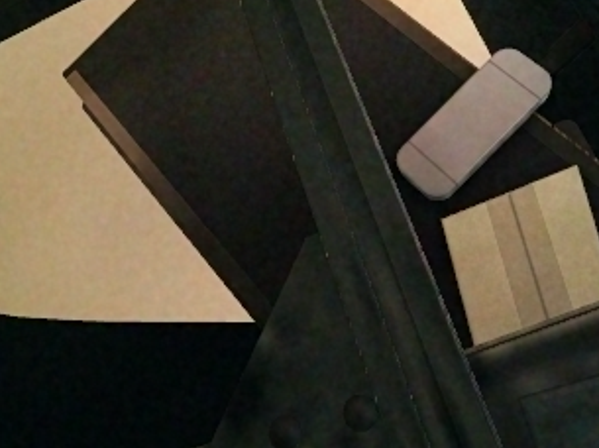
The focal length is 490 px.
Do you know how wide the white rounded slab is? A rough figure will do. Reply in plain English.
Approximately 0.04 meters.

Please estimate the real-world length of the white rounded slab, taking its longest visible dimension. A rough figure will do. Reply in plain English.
0.10 meters.

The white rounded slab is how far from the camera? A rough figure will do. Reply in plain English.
That's 0.28 meters.

